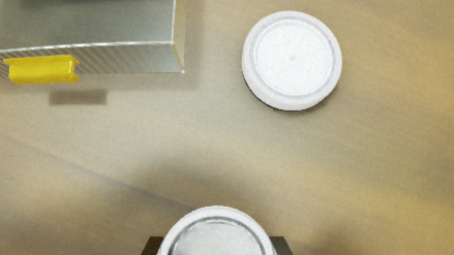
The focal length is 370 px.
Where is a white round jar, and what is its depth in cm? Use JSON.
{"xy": [294, 71], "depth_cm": 25.1}
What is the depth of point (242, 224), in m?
0.182
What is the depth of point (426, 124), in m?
0.268
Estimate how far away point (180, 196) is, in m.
0.266
